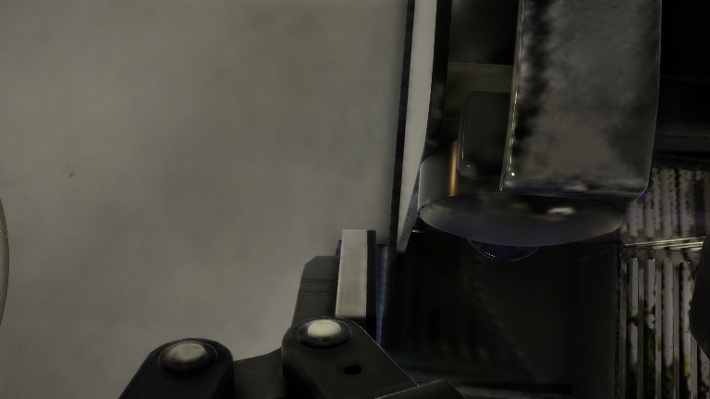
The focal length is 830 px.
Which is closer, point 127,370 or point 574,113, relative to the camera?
point 574,113

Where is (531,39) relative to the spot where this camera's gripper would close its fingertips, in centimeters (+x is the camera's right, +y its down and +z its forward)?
(1.4, -5.8, 6.3)

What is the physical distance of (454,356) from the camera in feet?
1.488

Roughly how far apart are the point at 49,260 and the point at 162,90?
12.0cm

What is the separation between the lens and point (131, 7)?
51.8cm

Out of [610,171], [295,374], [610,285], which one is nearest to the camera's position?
[295,374]

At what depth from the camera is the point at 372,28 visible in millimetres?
513

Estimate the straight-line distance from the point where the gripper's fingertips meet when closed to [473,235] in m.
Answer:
0.108

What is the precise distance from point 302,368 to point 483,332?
35.9cm

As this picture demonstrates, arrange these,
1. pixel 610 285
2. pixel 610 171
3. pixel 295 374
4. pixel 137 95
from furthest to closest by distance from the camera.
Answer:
pixel 137 95
pixel 610 285
pixel 610 171
pixel 295 374

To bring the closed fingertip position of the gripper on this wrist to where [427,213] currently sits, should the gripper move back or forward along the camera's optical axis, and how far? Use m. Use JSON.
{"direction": "forward", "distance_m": 0.106}

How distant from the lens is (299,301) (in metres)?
0.138

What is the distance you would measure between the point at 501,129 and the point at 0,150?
0.357 m

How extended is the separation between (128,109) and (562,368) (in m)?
0.292

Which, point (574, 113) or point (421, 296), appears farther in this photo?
point (421, 296)

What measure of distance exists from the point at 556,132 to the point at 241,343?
28.3 centimetres

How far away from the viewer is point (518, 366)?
1.479 ft

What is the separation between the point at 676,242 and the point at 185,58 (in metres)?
0.301

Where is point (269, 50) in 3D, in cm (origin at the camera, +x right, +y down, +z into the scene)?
(-5.2, -9.1, 51.0)

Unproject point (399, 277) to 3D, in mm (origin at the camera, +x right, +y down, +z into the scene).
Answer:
(25, 44, 466)

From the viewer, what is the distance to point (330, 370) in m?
0.108

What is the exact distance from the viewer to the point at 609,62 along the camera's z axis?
9.02 inches

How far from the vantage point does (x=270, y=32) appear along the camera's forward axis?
513 mm

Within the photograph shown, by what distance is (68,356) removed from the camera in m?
0.464

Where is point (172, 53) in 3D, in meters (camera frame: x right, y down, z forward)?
(-0.112, -0.090, 0.510)

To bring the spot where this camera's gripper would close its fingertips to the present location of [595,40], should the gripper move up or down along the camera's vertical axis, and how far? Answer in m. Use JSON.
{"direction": "up", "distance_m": 0.058}
